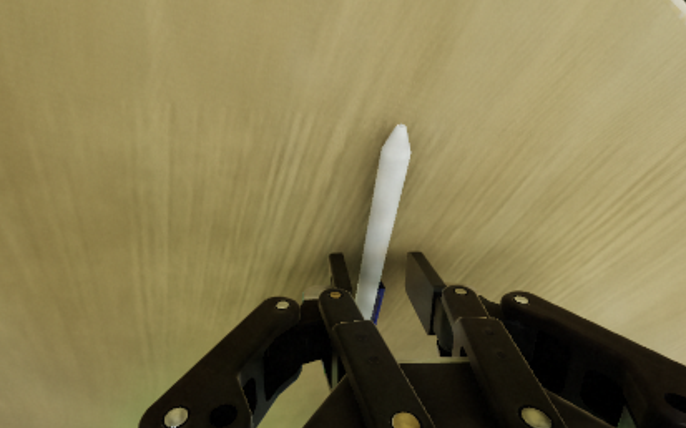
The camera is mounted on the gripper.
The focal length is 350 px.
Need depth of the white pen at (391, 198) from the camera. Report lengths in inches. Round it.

It's roughly 5 inches from the lens.

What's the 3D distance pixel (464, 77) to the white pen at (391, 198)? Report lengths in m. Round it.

Looks like 0.05 metres.

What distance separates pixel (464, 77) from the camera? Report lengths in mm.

Depth: 114 millimetres.

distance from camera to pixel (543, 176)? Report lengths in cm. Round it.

Around 15 centimetres.

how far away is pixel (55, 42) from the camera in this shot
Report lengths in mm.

Depth: 94 millimetres.

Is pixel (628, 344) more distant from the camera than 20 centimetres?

no

